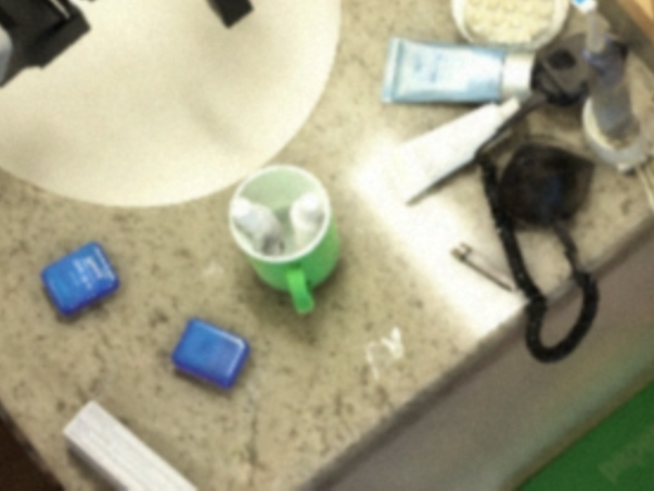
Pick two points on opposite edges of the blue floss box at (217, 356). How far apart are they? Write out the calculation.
Real span: about 5.3 cm
Endpoints: (180, 340), (242, 367)
Span in pixels = sqrt((242 - 180)^2 + (367 - 340)^2) = 68 px
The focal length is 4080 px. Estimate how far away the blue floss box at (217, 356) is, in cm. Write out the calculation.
Distance from the camera = focal length * real span / span in pixels = 4080 * 5.3 / 68 = 318.0 cm
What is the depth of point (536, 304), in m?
3.083
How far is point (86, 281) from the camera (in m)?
3.124
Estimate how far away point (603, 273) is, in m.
3.253
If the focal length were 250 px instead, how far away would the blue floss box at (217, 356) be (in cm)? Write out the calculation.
Distance from the camera = focal length * real span / span in pixels = 250 * 5.3 / 68 = 19.5 cm
